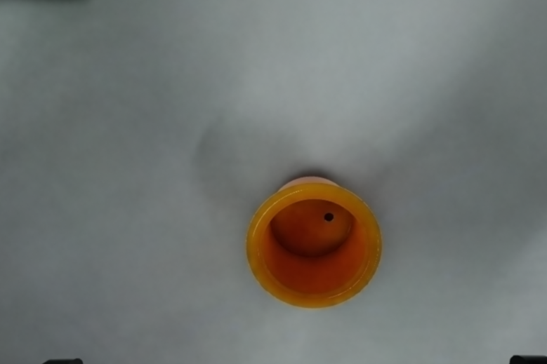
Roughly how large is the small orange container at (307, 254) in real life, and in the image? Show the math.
True size ≈ 5.0 cm
Edge pixels: (267, 292), (360, 199)
Apparent size = √((360 - 267)² + (292 - 199)²) = 132 px
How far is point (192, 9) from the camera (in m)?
0.124
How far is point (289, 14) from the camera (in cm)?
12.4
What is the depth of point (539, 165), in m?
0.137
